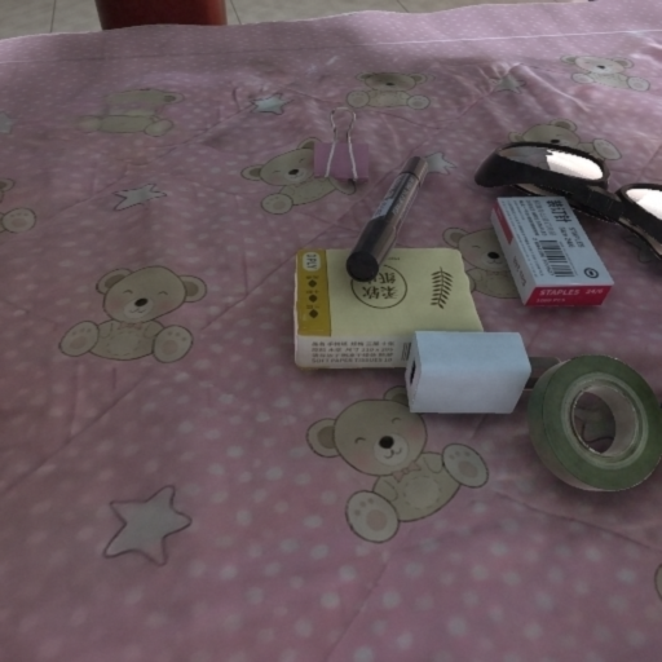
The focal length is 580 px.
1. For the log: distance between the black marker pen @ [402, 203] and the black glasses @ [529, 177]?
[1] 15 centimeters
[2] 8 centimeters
2
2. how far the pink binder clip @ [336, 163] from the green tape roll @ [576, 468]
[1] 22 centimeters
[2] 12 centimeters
1
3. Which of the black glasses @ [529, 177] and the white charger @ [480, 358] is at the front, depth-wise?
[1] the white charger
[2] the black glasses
1
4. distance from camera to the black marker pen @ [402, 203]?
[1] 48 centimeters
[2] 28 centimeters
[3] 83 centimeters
2
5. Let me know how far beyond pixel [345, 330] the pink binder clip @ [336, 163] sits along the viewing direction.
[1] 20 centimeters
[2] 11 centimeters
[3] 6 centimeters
2
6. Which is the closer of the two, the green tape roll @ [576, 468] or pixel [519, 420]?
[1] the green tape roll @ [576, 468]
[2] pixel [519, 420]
1
